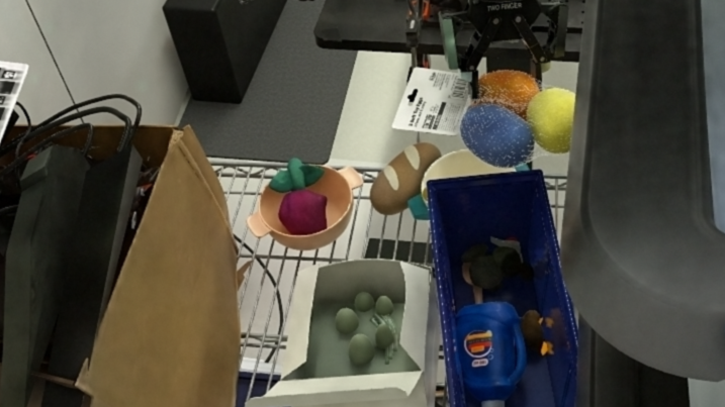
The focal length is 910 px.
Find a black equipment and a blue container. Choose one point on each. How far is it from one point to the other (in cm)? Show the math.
Black equipment: at (100, 228), depth ≈ 87.4 cm
Blue container: at (494, 367), depth ≈ 95.9 cm
Offset in the image plane ≈ 41.6 cm
Depth offset = 95.9 - 87.4 = 8.5 cm
Distance = √(offset in the image plane² + depth offset²) = √(41.6² + 8.5²) = 42.5 cm
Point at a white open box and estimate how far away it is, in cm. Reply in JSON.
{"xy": [377, 346], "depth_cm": 95.7}
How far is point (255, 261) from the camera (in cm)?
206.4
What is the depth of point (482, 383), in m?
0.959
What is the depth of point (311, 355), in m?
0.957
